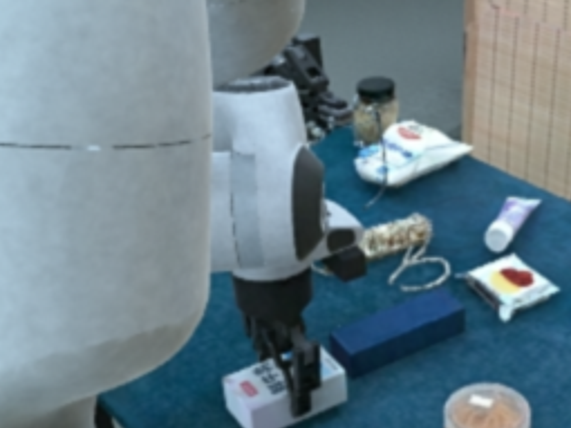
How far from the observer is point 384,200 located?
4.595 ft

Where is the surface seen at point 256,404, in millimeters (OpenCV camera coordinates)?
(-26, 187, 948)

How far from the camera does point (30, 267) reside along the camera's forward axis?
34.3 centimetres

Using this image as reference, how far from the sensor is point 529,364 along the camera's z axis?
1033mm

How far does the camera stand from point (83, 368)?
1.171 feet

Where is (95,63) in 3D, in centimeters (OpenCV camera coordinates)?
(-6.0, -4.9, 33.4)

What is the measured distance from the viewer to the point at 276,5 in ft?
1.872

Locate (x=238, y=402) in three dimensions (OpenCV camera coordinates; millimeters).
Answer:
(-43, 187, 965)

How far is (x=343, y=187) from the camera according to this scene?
1448 millimetres

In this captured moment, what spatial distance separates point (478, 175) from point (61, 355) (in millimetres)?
1160

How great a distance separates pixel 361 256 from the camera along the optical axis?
2.976ft

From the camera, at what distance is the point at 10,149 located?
1.098 ft

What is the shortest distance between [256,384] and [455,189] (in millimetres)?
561

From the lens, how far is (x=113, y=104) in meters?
0.338
